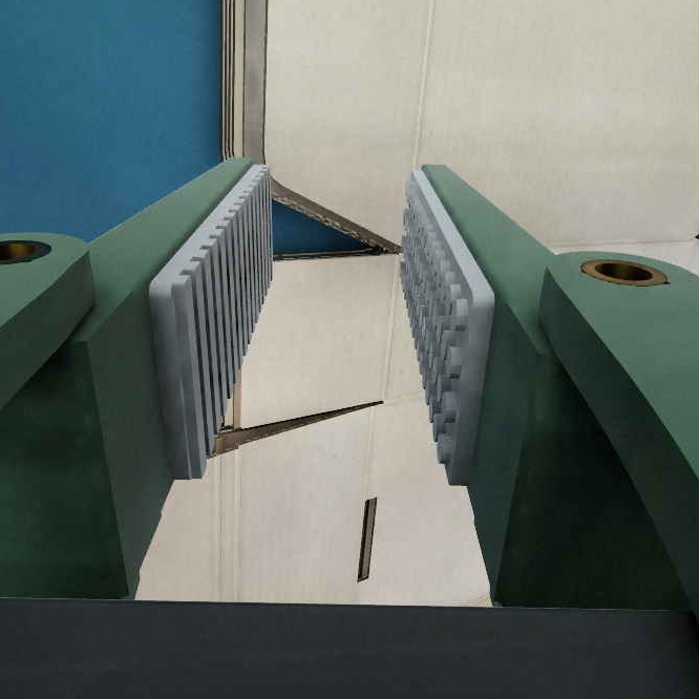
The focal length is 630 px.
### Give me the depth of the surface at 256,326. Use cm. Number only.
17.6

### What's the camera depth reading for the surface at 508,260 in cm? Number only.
6.3

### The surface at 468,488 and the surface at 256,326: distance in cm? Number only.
11.9

